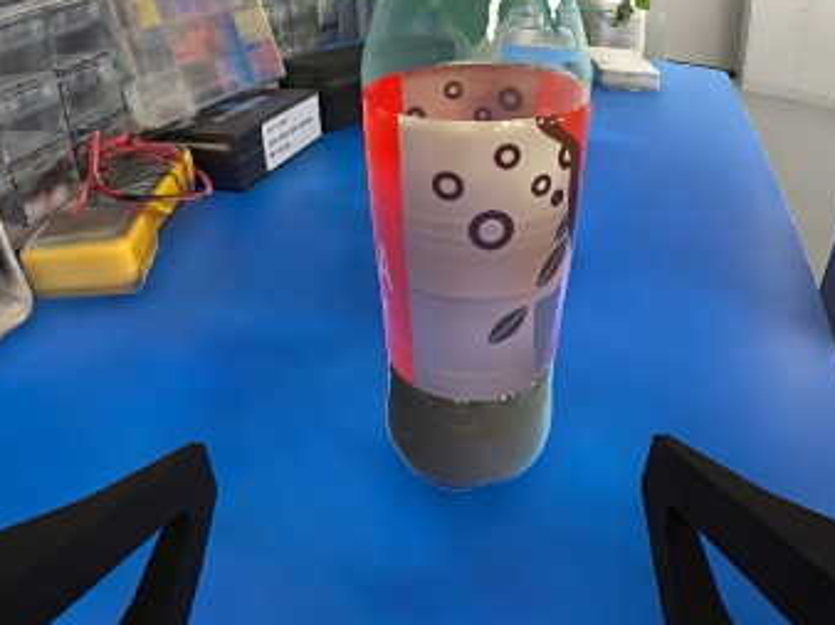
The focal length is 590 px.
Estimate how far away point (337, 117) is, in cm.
58.1
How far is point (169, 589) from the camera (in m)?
0.09
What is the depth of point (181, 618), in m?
0.09
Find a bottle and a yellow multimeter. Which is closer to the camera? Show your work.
Bottle: pixel (453, 166), depth ≈ 14.0 cm
Yellow multimeter: pixel (109, 240), depth ≈ 31.7 cm
Depths: 14.0 < 31.7
Answer: bottle
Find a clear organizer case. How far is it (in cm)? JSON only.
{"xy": [179, 48], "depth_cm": 45.4}
